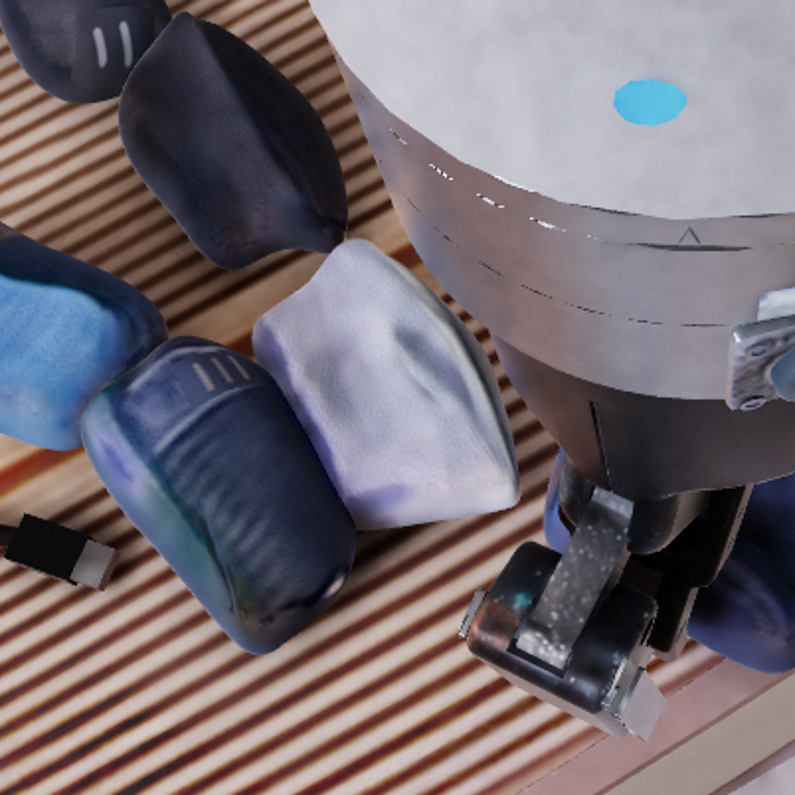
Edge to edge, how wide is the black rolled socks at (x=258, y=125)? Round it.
5 cm
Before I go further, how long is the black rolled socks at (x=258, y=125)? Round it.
8 cm
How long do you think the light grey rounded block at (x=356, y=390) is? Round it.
8 cm
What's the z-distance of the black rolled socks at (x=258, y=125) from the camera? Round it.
40 cm
